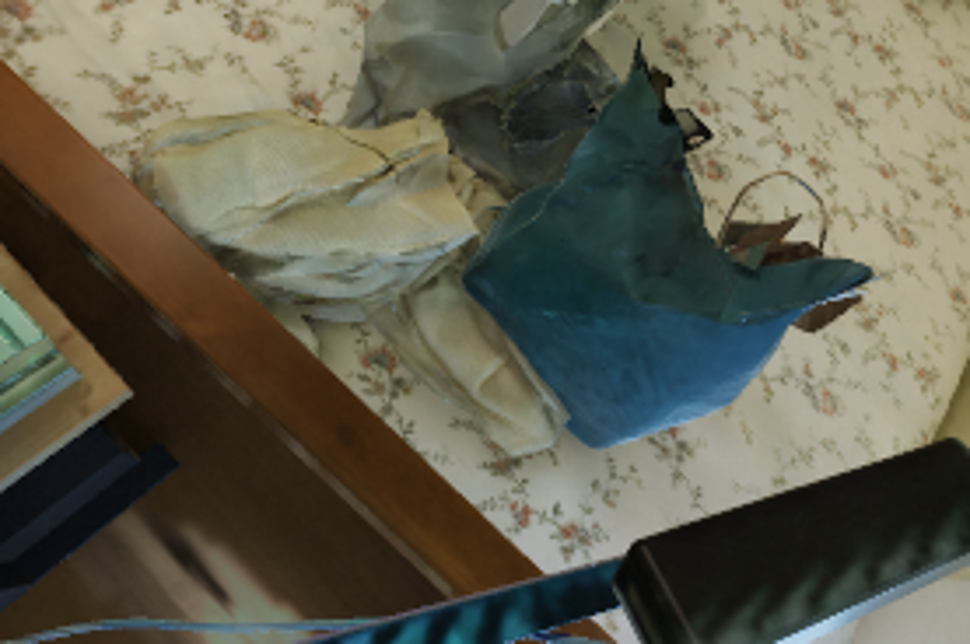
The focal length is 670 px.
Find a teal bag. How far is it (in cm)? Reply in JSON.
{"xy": [618, 274], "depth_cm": 56.1}
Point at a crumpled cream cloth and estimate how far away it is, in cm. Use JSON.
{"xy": [274, 194], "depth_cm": 60.9}
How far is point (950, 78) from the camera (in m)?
1.371
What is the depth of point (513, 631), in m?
0.268
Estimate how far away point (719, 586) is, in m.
0.203
